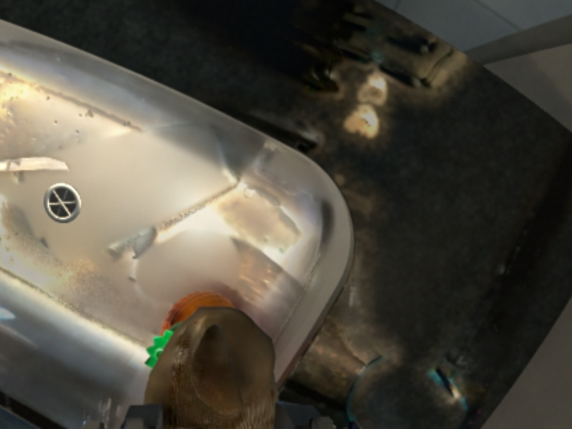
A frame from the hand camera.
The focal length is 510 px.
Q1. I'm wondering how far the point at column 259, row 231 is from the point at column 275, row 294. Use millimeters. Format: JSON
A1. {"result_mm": 67}

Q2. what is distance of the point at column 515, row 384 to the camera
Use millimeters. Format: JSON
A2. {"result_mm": 410}

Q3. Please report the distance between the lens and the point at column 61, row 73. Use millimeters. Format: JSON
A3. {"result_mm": 495}

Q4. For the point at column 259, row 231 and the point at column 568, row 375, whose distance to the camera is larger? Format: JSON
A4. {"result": "point at column 259, row 231"}

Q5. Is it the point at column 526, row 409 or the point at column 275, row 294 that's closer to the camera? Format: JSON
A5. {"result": "point at column 526, row 409"}

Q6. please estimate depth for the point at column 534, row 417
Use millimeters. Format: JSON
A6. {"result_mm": 362}

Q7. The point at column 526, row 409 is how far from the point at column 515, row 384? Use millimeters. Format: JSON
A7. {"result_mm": 35}

